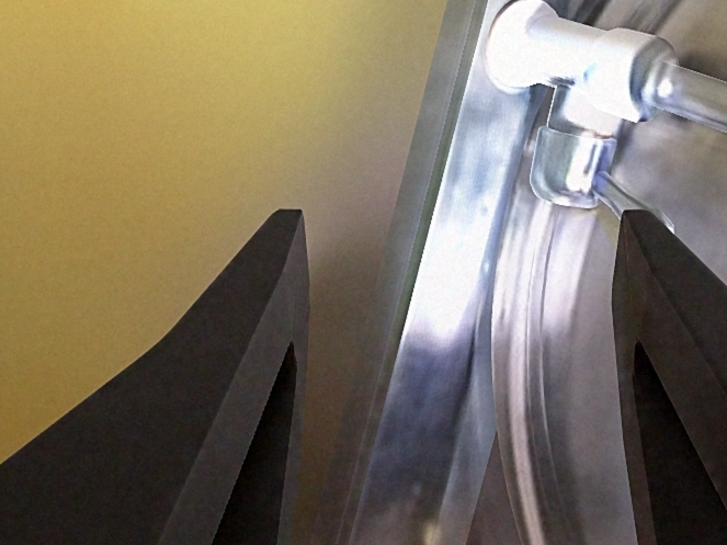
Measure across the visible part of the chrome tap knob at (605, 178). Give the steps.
Physical span ≈ 2.7 cm
Edge pixels: (600, 202), (616, 140)
Span in pixels = sqrt((616 - 600)^2 + (202 - 140)^2) = 64 px
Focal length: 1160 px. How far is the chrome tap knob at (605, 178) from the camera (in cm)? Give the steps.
Distance = focal length * physical span / span in pixels = 1160 * 2.7 / 64 = 48.9 cm
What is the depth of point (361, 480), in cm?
50.3
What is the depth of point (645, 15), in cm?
48.5
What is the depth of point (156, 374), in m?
0.090
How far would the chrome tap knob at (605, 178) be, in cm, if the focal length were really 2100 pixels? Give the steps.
Distance = focal length * physical span / span in pixels = 2100 * 2.7 / 64 = 88.6 cm
